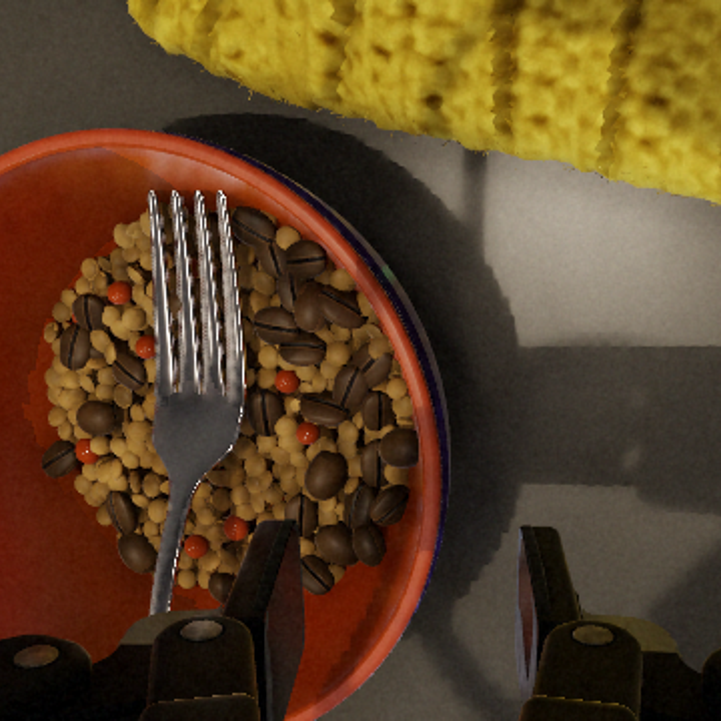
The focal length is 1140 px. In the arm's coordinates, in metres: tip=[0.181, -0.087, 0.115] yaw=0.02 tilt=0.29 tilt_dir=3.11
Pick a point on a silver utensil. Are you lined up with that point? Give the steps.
Silver utensil: at (189, 427)
Going straight down, the gripper lands at: (534, 425)
Error right in the image ≈ -0.080 m
Error up in the image ≈ 0.000 m
Image right, in the arm's axes = (cos(yaw), sin(yaw)) = (cos(0.02), sin(0.02)) = (1.000, 0.020)
Image up, in the arm's axes = (-sin(yaw), cos(yaw)) = (-0.020, 1.000)
Move = error right × image right + error up × image up = -0.080 × (1.000, 0.020) + 0.000 × (-0.020, 1.000) = (-0.080, -0.002) m
Goal = tip + move = (0.181, -0.087) + (-0.080, -0.002) = (0.101, -0.089) m
Length of the move = √((-0.080)² + (-0.002)²) = 0.080 m
Lined up (within 0.02 m)? 0.080 ≥ 0.02, so no
